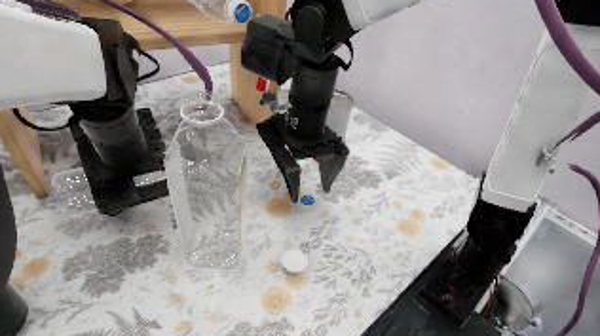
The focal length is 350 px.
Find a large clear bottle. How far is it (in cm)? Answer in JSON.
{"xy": [202, 221], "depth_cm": 40.2}
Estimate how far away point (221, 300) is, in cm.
45.5
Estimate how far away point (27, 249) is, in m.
0.465
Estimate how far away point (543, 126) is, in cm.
34.6
